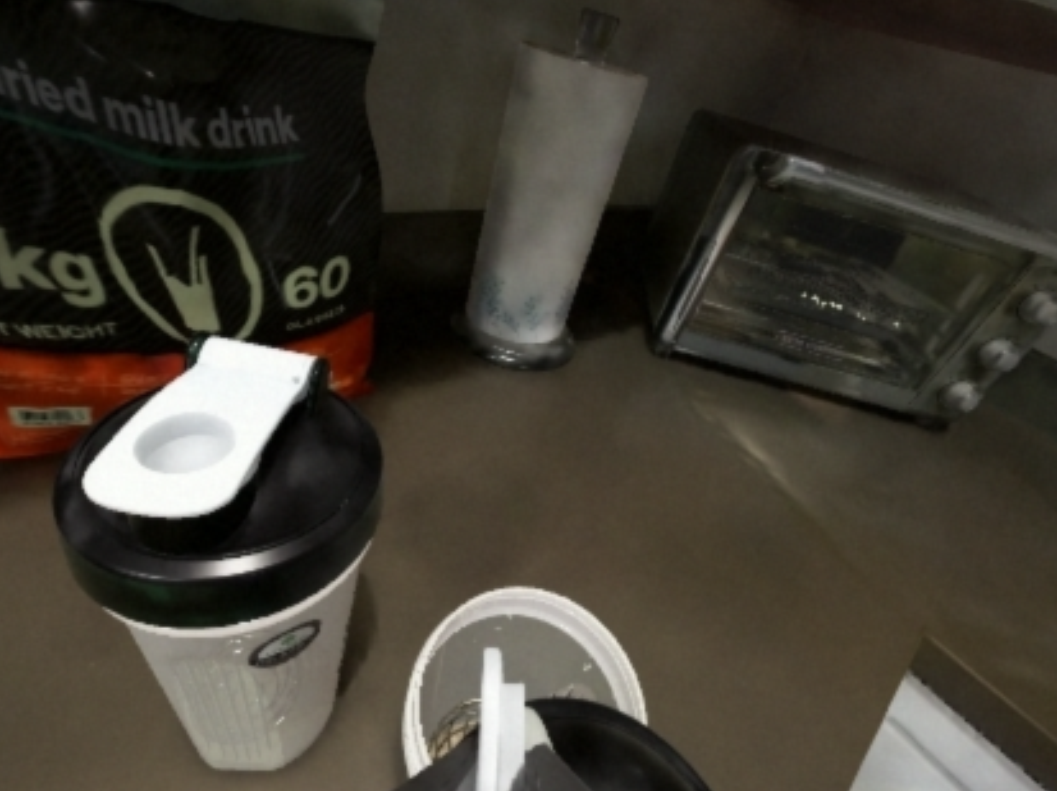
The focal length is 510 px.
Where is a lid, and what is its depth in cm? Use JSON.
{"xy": [259, 500], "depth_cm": 14.7}
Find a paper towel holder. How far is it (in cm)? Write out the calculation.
Pixel: (559, 351)
Opposite edges: (450, 327), (573, 356)
Size in the image = sqrt((573 - 450)**2 + (356 - 327)**2) = 126 px
Actual size ~ 15.3 cm
Depth = focal length * actual size / size in the image = 510 * 15.3 / 126 = 61.9 cm
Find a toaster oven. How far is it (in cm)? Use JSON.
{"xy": [766, 229], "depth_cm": 58.2}
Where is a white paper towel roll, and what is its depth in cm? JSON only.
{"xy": [525, 282], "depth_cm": 54.8}
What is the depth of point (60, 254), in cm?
31.2
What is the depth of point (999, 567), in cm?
53.3
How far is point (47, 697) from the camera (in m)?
0.262
